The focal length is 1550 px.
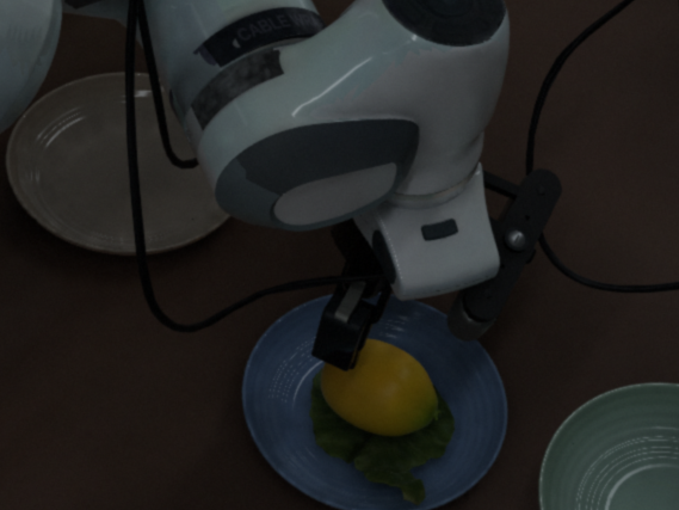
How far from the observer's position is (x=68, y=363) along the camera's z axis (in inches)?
46.03

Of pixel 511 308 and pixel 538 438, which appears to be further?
pixel 511 308

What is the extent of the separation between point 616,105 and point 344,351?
0.52 meters

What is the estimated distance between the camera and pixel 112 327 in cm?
119.5

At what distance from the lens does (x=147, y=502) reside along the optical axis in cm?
110.3

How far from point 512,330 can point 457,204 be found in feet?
1.15

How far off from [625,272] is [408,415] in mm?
282

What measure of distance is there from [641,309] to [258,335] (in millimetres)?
317

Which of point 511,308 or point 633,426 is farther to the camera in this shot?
point 511,308

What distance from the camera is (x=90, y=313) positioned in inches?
47.28

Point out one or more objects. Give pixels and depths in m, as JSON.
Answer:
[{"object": "yellow lemon", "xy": [403, 398], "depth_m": 1.105}]

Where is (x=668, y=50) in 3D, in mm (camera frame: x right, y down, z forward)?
(315, -195, 1476)

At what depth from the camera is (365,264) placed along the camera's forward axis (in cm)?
97.8

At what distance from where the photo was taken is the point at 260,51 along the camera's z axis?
0.81 metres

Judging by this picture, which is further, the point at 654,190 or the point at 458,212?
the point at 654,190

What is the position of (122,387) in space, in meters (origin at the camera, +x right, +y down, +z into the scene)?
(-0.162, 0.099, 1.161)

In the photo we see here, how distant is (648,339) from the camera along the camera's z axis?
4.100 ft

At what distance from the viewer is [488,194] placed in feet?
4.36
